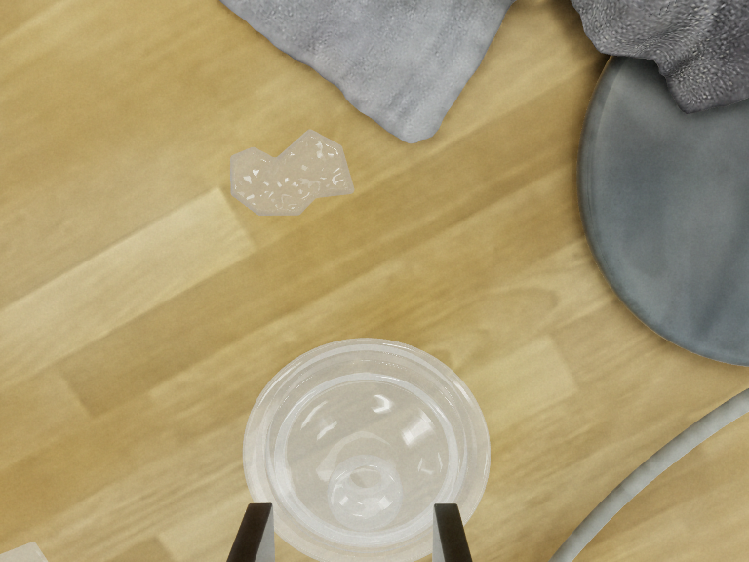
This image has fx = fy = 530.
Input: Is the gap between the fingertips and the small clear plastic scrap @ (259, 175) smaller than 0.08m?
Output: No.
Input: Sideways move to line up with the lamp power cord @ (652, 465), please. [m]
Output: 0.104m right.
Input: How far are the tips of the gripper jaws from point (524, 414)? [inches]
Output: 3.3in.
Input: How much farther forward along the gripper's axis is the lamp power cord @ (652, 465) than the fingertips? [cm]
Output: 2.5cm.
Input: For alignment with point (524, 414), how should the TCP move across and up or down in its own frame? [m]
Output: 0.065m right, then 0.015m up.
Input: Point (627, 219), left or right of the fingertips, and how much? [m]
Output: 0.095m right.
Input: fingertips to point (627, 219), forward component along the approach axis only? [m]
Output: 0.040m.
